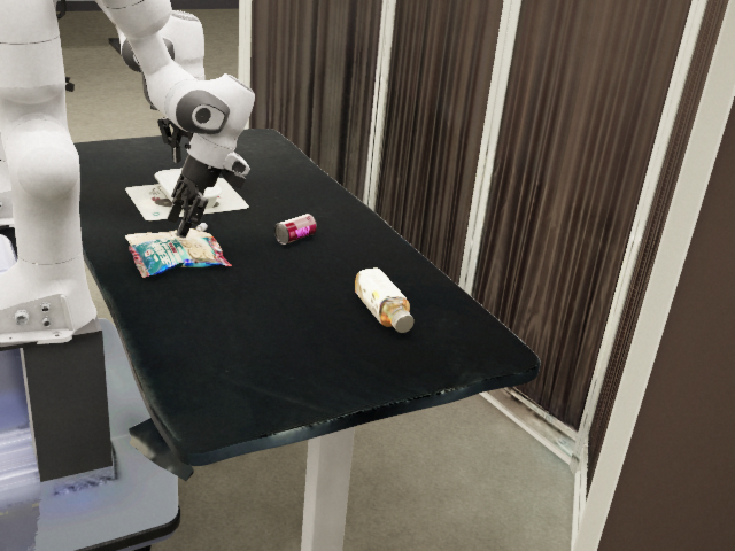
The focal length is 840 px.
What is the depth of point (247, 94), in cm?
167.2
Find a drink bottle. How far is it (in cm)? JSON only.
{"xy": [374, 292], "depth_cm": 166.5}
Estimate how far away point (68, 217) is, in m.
1.453
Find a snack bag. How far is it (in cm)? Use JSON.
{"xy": [167, 255], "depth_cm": 176.5}
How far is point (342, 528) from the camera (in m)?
1.804
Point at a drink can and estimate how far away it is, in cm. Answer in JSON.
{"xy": [291, 230], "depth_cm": 191.1}
